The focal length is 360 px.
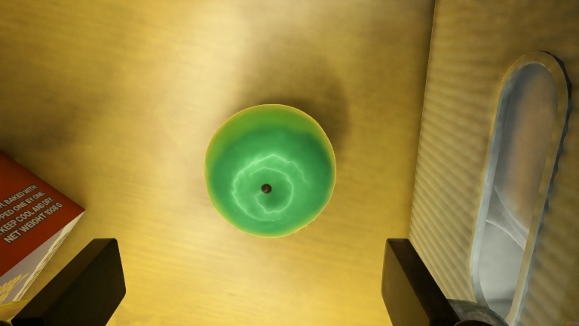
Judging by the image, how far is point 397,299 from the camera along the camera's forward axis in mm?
101

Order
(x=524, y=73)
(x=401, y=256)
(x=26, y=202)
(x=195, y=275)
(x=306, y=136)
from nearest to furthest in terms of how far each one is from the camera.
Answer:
(x=401, y=256), (x=524, y=73), (x=306, y=136), (x=26, y=202), (x=195, y=275)

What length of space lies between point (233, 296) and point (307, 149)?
0.534 ft

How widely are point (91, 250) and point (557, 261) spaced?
14.2cm

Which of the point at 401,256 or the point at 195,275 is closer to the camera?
the point at 401,256

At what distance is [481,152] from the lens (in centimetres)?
15.7

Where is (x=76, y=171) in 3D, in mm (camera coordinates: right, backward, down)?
(-151, -252, 6)

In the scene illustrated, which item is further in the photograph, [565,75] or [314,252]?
[314,252]

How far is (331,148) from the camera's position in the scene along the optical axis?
202mm

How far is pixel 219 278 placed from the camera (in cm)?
28.0

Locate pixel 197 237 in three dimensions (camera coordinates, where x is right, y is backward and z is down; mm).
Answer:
(-70, -268, 56)

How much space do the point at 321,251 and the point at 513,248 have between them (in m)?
0.143

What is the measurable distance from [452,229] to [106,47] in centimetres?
23.2

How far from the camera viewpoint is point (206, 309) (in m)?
0.289

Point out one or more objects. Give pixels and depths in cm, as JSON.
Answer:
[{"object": "round green fruit", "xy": [264, 185], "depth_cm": 18.6}]

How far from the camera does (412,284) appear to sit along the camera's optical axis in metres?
0.090

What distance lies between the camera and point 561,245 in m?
0.109

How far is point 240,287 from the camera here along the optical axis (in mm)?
282
